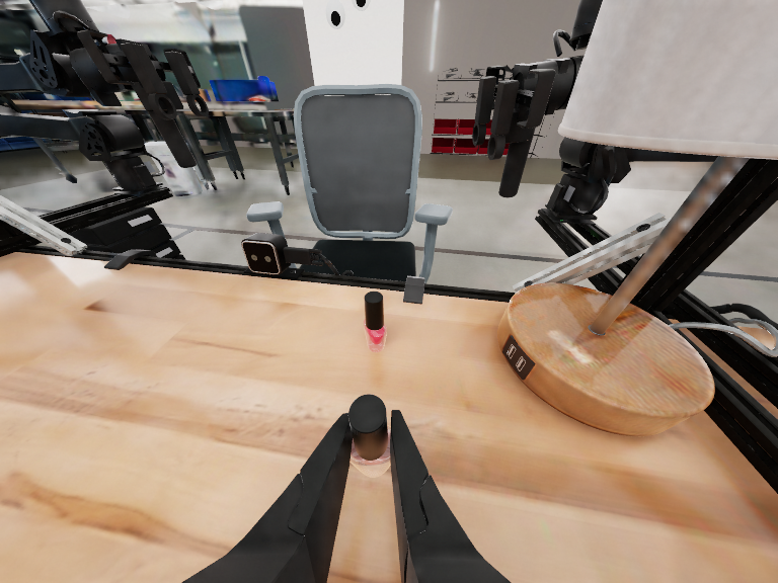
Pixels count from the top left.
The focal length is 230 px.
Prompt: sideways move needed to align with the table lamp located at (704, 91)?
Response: right 10.8 centimetres

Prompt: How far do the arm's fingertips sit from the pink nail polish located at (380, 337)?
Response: 8.7 centimetres

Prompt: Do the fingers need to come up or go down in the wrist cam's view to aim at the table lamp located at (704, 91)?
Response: up

